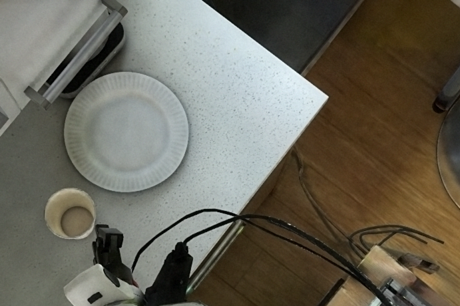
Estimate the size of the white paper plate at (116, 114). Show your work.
Actual size ≈ 22.8 cm
Edge pixels: (63, 132), (188, 132)
Apparent size = 188 - 63 = 125 px
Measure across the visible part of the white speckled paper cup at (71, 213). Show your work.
Actual size ≈ 8.9 cm
Edge pixels: (43, 213), (95, 213)
Apparent size = 95 - 43 = 52 px
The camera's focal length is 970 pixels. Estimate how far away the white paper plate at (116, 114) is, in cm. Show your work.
Depth = focal length * actual size / apparent size = 970 * 22.8 / 125 = 176.9 cm
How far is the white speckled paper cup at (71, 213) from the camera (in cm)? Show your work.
Depth = focal length * actual size / apparent size = 970 * 8.9 / 52 = 166.0 cm
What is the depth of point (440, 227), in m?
2.747
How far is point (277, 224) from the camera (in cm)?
142.7
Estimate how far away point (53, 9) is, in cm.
114.7
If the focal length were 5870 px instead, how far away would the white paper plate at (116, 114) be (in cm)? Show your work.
Depth = focal length * actual size / apparent size = 5870 * 22.8 / 125 = 1070.7 cm
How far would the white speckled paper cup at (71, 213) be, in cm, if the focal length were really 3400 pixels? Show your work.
Depth = focal length * actual size / apparent size = 3400 * 8.9 / 52 = 581.9 cm
